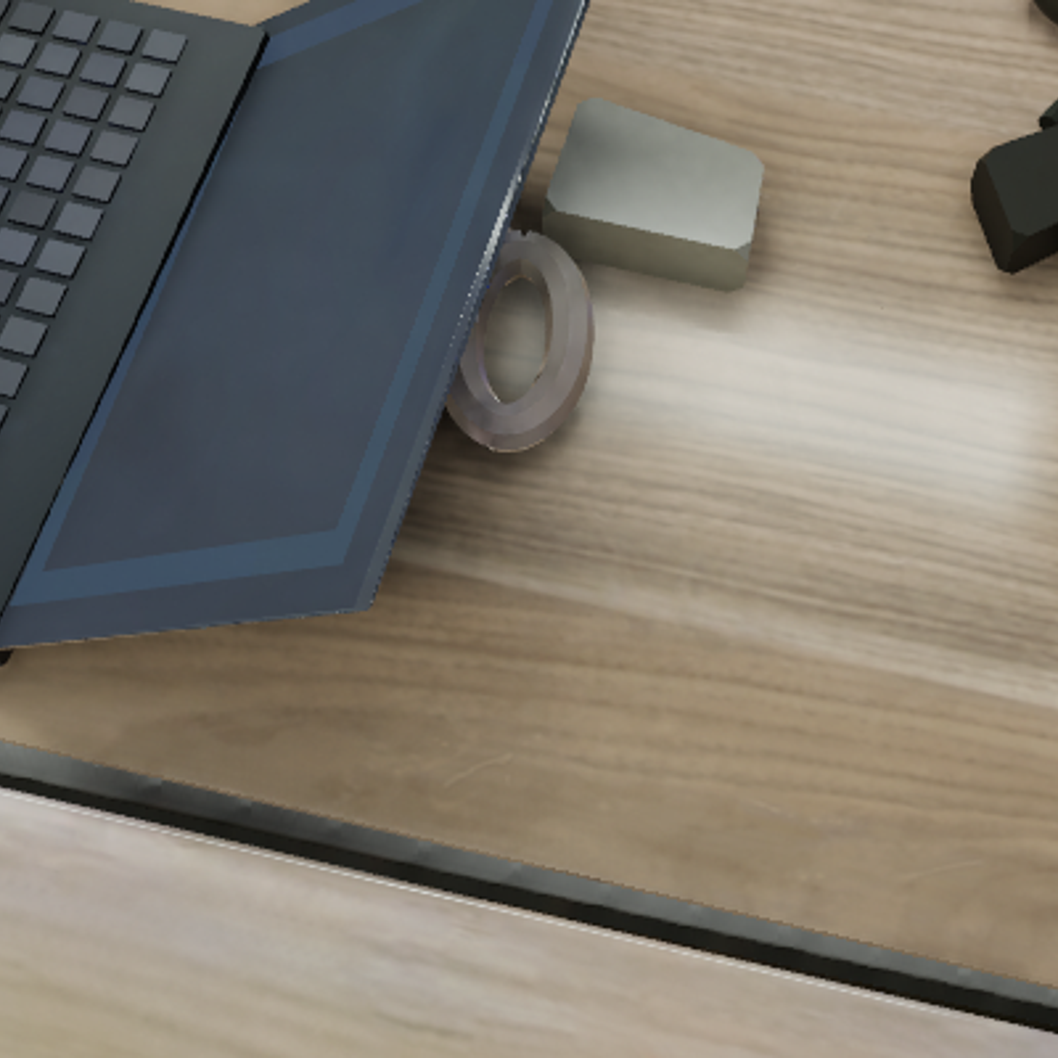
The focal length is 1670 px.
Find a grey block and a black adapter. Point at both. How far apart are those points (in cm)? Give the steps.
Grey block: pixel (638, 167), depth ≈ 56.2 cm
Black adapter: pixel (1024, 210), depth ≈ 56.1 cm
Gap across the image ≈ 13.0 cm
Depth gap = 56.2 − 56.1 = 0.1 cm
Total distance = √(gap across the image² + depth gap²) = √(13.0² + 0.1²) = 13.0 cm
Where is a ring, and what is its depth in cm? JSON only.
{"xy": [514, 421], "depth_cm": 52.8}
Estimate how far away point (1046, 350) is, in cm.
56.4
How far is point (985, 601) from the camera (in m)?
0.522
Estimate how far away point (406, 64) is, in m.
0.530
